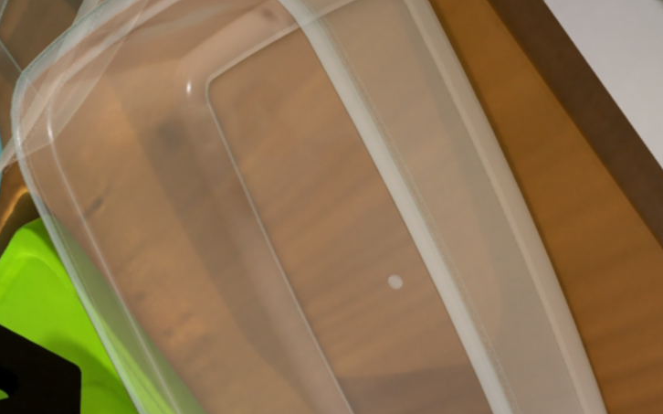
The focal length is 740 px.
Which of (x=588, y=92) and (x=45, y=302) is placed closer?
(x=588, y=92)

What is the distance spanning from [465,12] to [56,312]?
0.23m

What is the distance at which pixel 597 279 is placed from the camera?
0.17 m

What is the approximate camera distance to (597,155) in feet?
0.54

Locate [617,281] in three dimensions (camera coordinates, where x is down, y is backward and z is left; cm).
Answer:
(1.8, -17.3, -6.7)

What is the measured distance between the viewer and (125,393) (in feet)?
1.01

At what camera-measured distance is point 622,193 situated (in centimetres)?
16.5

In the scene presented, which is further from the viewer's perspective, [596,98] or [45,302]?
[45,302]

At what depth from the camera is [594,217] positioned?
0.17 m

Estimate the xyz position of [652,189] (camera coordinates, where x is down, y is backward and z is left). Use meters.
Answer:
(-0.004, -0.174, -0.075)

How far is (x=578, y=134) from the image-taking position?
6.49 inches

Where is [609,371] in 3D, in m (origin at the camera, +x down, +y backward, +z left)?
(0.041, -0.183, -0.069)

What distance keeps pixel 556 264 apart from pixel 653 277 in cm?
2.2

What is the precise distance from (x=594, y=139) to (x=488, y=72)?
28 mm

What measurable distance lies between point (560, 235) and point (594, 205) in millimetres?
12

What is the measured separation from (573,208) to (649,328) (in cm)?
3.3

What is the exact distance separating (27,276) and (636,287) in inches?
9.76

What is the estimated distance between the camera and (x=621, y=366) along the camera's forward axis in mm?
181

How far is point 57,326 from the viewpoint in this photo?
12.56 inches

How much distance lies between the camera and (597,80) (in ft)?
0.60
